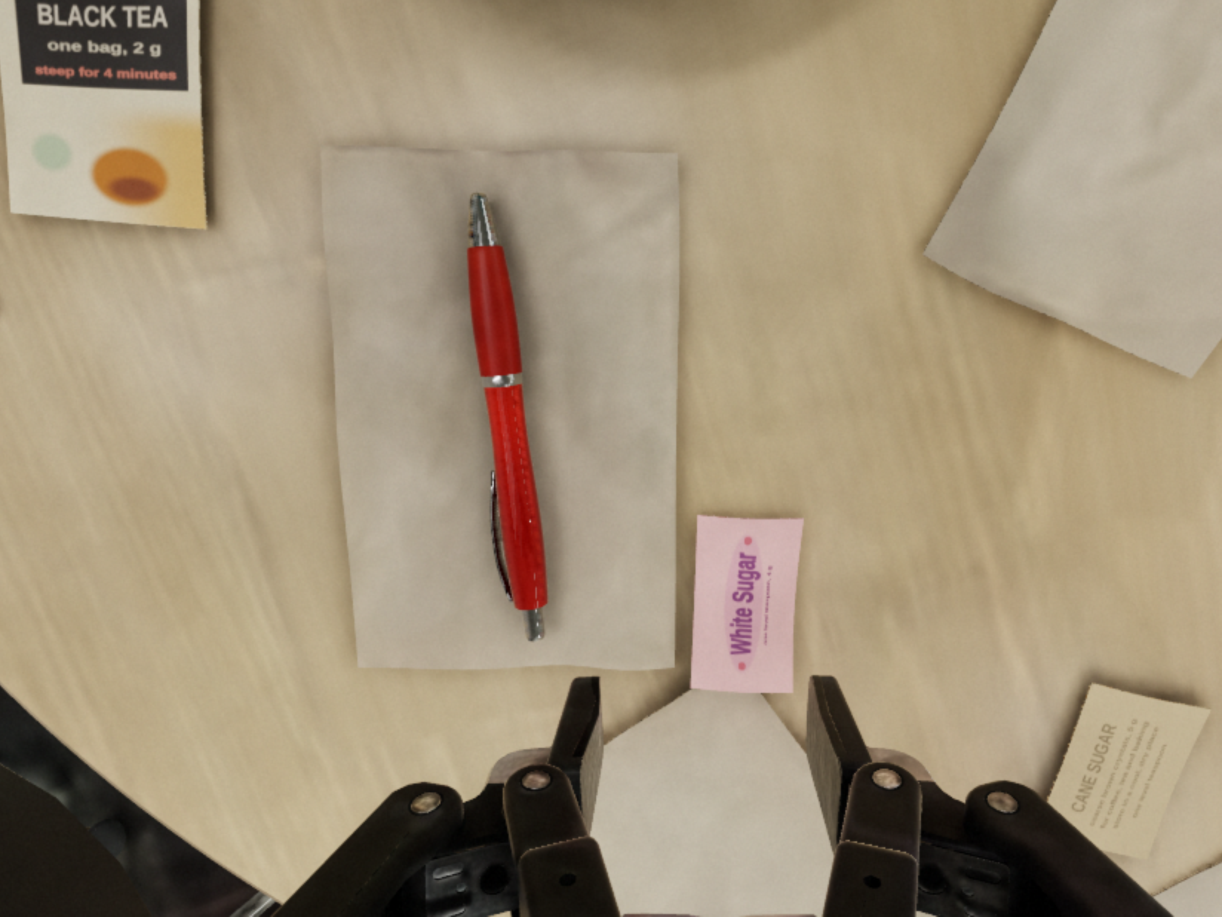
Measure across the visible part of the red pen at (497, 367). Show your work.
True size ≈ 13.7 cm
Edge pixels: (476, 193), (530, 640)
Size in pixels = sqrt((530 - 476)^2 + (640 - 193)^2) = 450 px
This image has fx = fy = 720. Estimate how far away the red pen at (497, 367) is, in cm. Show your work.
Depth = focal length * true size / size in pixels = 720 * 13.7 / 450 = 21.9 cm
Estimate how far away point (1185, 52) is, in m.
0.209
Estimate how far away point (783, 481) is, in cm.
23.6
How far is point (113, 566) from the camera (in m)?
0.239
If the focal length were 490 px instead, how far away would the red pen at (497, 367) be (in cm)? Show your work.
Depth = focal length * true size / size in pixels = 490 * 13.7 / 450 = 14.9 cm
